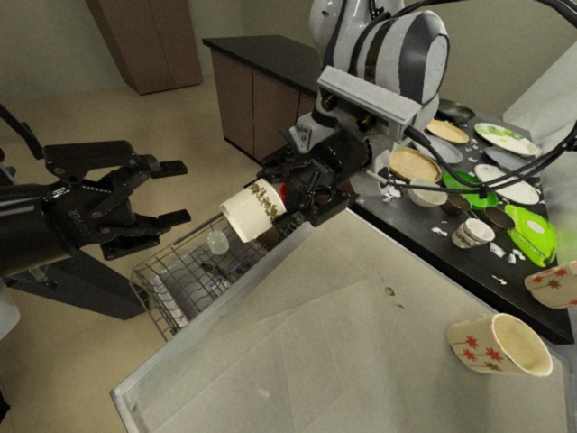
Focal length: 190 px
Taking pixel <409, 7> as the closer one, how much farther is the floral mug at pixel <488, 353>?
Approx. 6.9 centimetres.
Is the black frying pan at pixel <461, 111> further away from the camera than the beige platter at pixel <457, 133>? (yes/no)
Yes.
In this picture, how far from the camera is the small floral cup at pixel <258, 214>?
Approx. 23.2 centimetres.
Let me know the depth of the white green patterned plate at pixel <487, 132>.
Approx. 104.9 centimetres.
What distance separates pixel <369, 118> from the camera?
Approx. 21.0 centimetres.
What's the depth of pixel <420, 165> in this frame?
Approx. 75.0 centimetres.
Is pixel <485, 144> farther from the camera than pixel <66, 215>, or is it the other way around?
Pixel <485, 144>.
